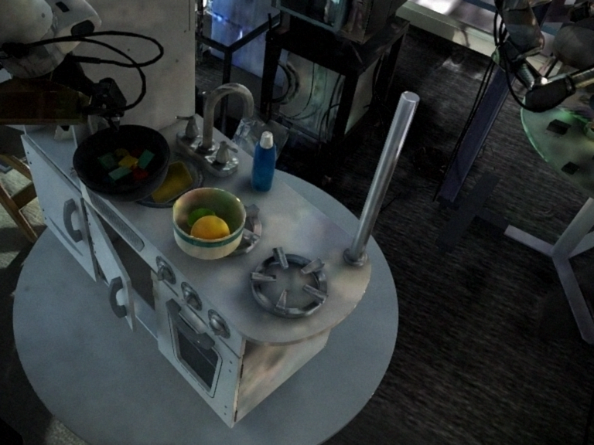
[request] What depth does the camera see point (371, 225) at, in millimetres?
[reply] 964 mm
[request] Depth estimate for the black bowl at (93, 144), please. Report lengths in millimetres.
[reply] 1069 mm
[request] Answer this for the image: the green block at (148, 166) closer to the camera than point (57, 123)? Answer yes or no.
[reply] No
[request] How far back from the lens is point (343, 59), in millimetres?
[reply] 2389 mm
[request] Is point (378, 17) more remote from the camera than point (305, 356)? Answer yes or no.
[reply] Yes
